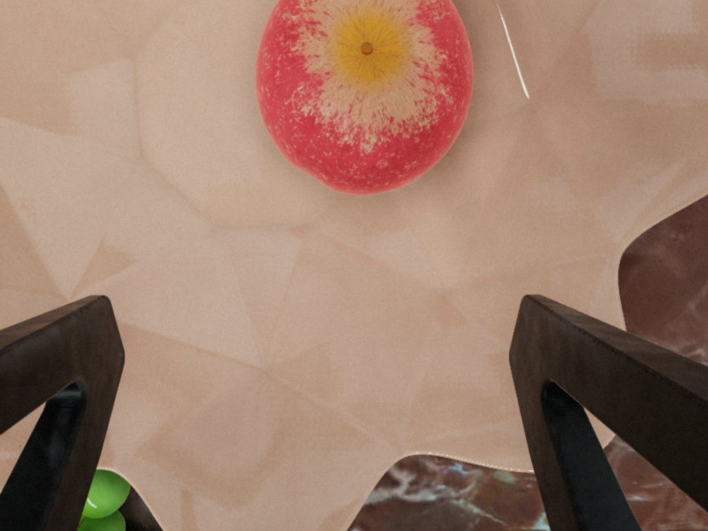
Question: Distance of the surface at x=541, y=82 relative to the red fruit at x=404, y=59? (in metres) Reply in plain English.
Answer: Looks like 0.059m.

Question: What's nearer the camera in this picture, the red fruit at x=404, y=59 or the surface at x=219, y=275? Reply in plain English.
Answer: The nearer one is the red fruit at x=404, y=59.

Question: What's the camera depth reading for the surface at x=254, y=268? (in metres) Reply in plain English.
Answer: It's 0.177m away.

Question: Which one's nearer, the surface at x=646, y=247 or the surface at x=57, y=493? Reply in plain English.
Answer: Going with the surface at x=57, y=493.

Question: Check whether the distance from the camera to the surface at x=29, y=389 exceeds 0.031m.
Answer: yes

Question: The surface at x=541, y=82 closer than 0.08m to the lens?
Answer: no

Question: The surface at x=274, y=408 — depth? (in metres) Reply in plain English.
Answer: It's 0.162m away.

